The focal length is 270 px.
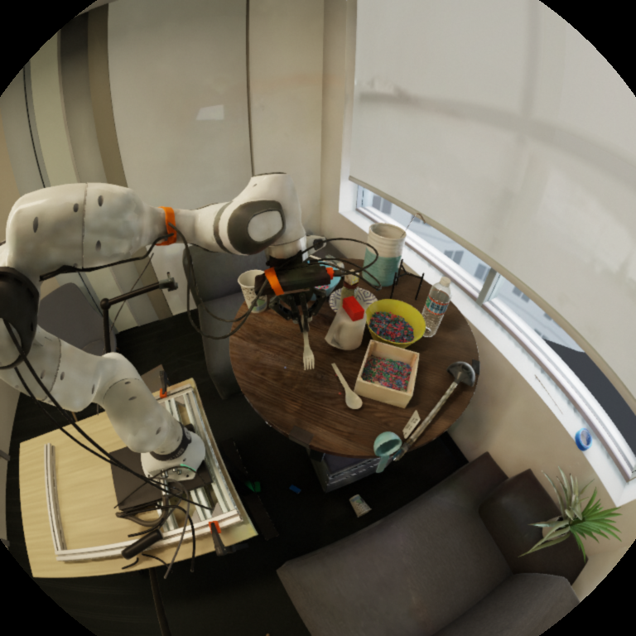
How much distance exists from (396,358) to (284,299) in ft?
1.082

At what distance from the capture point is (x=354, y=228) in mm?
1806

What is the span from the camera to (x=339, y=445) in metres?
0.529

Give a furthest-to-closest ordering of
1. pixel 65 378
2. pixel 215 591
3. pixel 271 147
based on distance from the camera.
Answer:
pixel 271 147 → pixel 215 591 → pixel 65 378

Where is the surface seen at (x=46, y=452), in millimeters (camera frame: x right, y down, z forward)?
(-1056, 524, 550)

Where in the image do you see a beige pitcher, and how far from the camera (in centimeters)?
[345, 336], 68.6 centimeters

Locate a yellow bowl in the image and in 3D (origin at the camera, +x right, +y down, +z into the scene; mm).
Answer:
[420, 323], at (293, 15, 728)

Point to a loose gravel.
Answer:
(402, 366)

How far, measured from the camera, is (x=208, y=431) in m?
0.776

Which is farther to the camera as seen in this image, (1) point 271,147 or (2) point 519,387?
(1) point 271,147

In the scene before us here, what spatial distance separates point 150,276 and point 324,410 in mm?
2020

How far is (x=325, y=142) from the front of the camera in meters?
1.754

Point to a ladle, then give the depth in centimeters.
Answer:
(457, 372), 58.9 centimeters

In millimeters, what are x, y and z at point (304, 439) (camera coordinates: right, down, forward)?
(-30, 263, 537)

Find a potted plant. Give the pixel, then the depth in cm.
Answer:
[565,489], 56.4 cm

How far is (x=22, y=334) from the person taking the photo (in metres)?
0.156

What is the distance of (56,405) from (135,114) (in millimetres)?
1931

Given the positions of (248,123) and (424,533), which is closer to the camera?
(424,533)

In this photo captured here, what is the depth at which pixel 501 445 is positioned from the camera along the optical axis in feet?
3.313

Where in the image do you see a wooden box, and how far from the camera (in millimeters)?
(393,396), 574 millimeters

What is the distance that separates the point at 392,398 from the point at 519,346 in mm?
854

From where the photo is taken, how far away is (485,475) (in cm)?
97.5

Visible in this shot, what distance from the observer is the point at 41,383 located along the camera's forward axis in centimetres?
16.8
